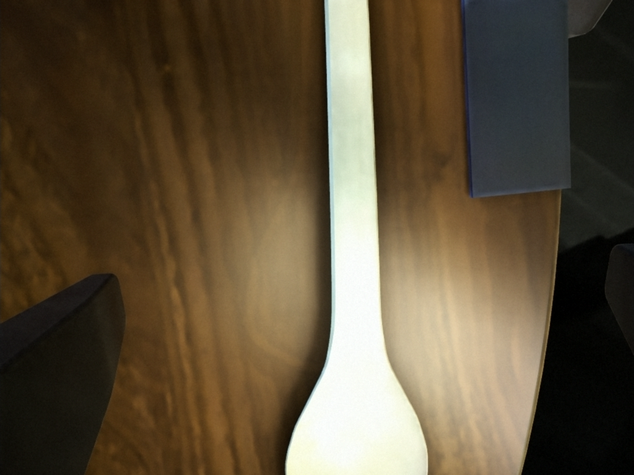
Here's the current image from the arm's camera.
- What is the depth value of the point at (525, 352)?
- Roughly 17.4 centimeters
- Is the point at (72, 375) farther from the camera than the point at (331, 415)?
- No
- Which would the camera see as farther away: the point at (442, 443) or the point at (338, 131)?
- The point at (442, 443)
- Judging from the image, how far is the point at (72, 375) from the white spoon at (368, 406)?
- Roughly 9.3 centimeters
- Give me the depth of the white spoon at (368, 406).
- Roughly 16.6 centimeters
- dist the point at (230, 107) to the point at (338, 131)?
- Roughly 2.7 centimeters
- Has the point at (602, 368) got more than 78 centimeters of space between it and the camera?
- Yes
- How far into the scene is the point at (230, 107), counting from the camera?
- Roughly 15.4 centimeters
